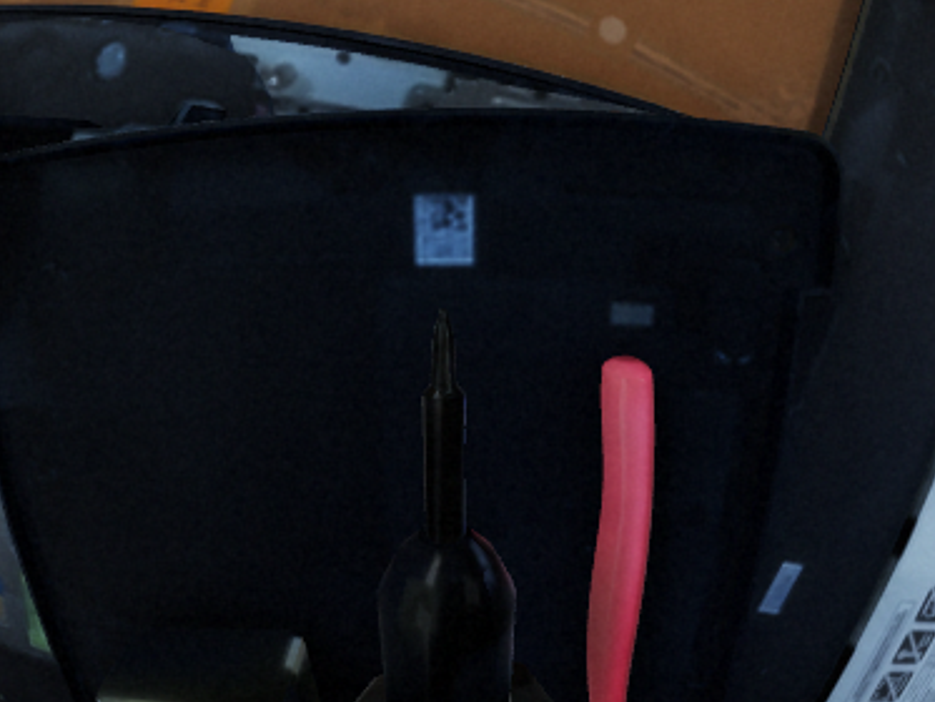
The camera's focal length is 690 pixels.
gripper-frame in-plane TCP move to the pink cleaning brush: 3.5 cm to the right and 1.3 cm up
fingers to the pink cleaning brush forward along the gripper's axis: 3.8 cm
